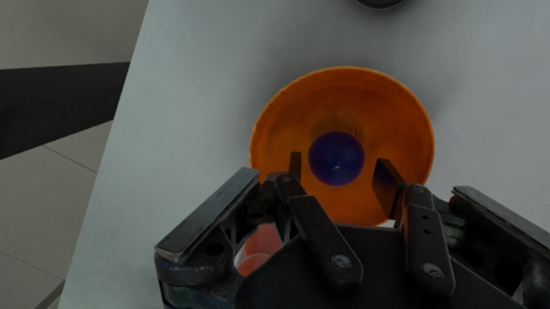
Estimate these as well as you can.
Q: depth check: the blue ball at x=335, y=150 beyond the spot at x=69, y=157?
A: no
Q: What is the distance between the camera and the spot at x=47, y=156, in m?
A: 1.132 meters
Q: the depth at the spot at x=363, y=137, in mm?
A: 198 millimeters
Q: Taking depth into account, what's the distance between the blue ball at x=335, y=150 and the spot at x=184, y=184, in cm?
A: 15.0 centimeters
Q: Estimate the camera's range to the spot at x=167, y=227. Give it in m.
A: 0.266 meters
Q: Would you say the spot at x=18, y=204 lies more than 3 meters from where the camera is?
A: no
